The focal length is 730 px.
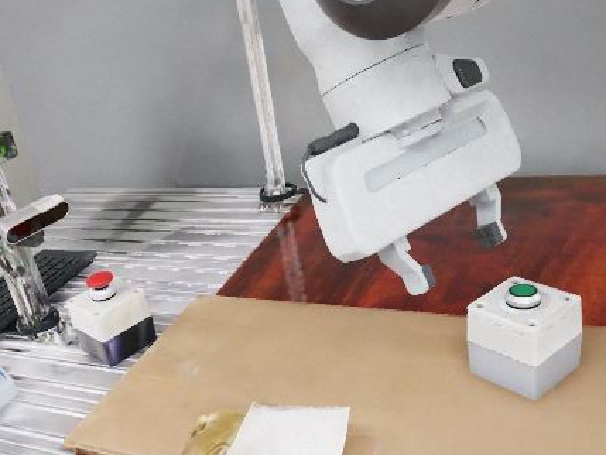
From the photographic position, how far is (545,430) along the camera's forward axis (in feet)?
2.031

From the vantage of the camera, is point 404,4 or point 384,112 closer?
point 404,4

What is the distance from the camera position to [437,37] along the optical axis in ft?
3.605

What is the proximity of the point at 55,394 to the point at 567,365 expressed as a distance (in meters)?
0.532

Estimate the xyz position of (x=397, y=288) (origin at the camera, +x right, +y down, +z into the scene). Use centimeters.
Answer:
(11.3, 7.5, 89.0)

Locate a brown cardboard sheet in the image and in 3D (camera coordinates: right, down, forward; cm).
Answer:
[411, 442], at (9.3, 18.6, 62.5)

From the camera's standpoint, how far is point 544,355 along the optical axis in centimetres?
64.2

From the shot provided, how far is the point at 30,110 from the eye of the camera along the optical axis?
4.644ft

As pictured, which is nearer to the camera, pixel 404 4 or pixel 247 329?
pixel 404 4

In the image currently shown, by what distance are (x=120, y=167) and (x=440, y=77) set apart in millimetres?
954

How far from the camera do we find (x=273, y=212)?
1.166 m

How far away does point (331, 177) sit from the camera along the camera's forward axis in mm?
520

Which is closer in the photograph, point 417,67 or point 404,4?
point 404,4

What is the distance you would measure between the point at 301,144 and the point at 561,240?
47.3 centimetres

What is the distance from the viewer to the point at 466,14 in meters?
1.072

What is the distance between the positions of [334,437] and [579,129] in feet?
2.289

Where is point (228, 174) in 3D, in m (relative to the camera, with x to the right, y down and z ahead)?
(-0.138, -0.095, 1.323)

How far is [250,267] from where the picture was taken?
3.283 feet
